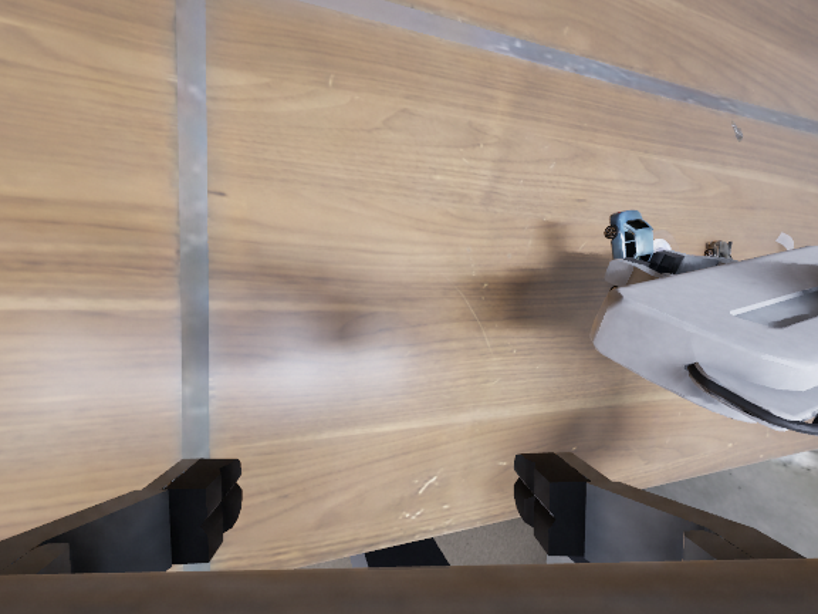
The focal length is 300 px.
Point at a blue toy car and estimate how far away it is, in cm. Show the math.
Pixel: (641, 243)
Edges: (629, 210), (629, 257)
Size in the image = 257 - 210 = 47 px
Real size ≈ 3.6 cm
Depth = focal length · real size / size in the image = 300 · 3.6 / 47 = 23.0 cm
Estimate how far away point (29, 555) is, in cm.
4.7
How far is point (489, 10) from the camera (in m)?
0.273
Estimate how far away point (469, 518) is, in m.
0.293
